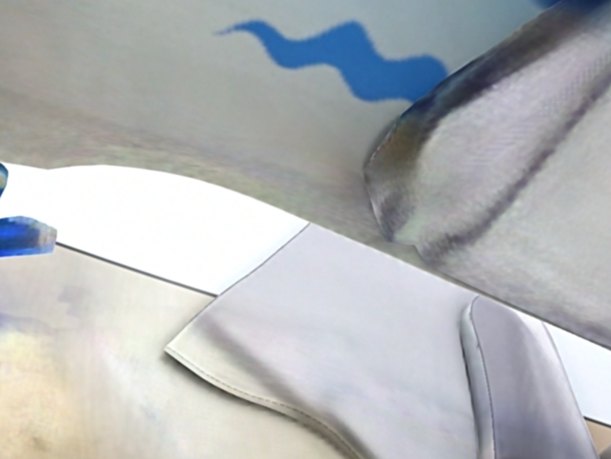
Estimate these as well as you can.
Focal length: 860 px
Would you say the grey cloth @ (313,318) sits under 30 inches away from the camera?
Answer:
yes
What's the length of the vector from the grey cloth @ (313,318) to pixel (293,192), in inches?
Answer:
~8.4 inches
Estimate the camera's range to pixel (389,72). In inches, please.
Answer:
~4.6 inches
Please report the distance between the lens and pixel (142,57). In inches, please.
Answer:
~4.6 inches
How much distance lies between pixel (582,333) and pixel (142,57), point to point, in inches?
Answer:
~3.4 inches
What's the z-distance of pixel (100,38) from the camera, in inches?
Answer:
~4.5 inches
Which one is less deep in the scene, pixel (214,21) or pixel (411,353)?
Answer:
pixel (214,21)
